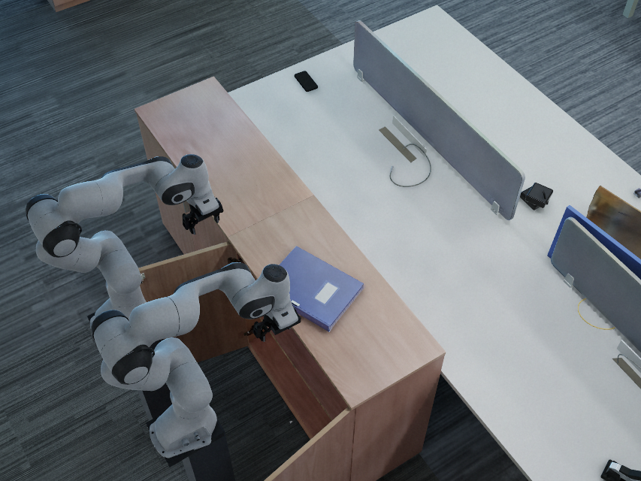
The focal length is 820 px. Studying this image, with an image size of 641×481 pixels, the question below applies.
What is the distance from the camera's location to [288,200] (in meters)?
3.42

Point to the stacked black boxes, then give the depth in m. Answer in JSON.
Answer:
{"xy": [539, 199], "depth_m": 3.526}

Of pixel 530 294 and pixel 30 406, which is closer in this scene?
pixel 530 294

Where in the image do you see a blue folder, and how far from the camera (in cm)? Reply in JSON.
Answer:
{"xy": [315, 300], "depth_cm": 306.3}

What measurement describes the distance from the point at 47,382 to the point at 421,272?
73.84 inches

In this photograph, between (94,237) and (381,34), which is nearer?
(94,237)

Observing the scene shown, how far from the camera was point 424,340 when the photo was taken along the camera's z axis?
300.2cm

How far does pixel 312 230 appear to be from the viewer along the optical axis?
10.887 feet

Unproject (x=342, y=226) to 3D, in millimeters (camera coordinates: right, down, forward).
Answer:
(94, -60, 3525)

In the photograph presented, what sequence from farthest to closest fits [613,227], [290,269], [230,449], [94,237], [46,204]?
[230,449] → [613,227] → [290,269] → [94,237] → [46,204]

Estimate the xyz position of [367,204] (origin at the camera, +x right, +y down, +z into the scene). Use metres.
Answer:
(0.209, -0.161, 3.603)

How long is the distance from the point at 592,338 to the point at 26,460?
249.5 cm

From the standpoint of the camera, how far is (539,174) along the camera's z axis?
3.71m

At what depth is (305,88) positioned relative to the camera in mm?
4052

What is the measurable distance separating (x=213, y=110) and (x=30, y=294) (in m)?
1.40

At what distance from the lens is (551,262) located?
134.12 inches

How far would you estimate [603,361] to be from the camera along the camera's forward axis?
312.1 centimetres

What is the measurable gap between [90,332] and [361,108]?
1.74 meters

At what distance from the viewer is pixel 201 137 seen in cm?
364.2
